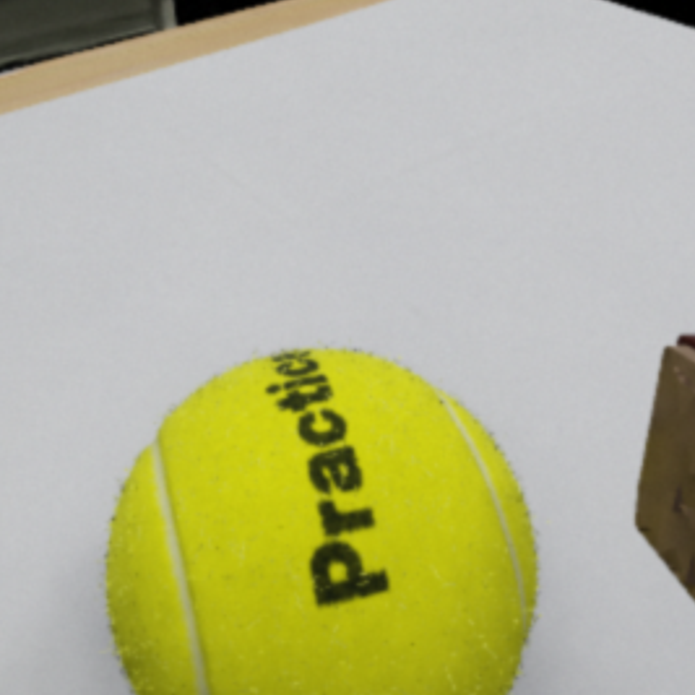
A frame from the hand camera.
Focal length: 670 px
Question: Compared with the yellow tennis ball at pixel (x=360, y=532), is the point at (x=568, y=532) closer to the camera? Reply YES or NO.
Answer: NO.

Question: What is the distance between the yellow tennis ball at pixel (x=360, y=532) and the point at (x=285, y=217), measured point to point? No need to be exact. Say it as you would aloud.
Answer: Eighteen centimetres.

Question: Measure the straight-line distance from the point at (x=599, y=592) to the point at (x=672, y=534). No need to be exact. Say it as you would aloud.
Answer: Eight centimetres.

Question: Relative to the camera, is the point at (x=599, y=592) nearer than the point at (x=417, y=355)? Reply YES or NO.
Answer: YES.

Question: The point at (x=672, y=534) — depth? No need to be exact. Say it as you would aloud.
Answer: Seven centimetres.

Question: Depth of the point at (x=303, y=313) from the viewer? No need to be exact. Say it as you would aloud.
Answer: Twenty centimetres.

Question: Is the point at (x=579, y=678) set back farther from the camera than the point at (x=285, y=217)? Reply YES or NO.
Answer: NO.

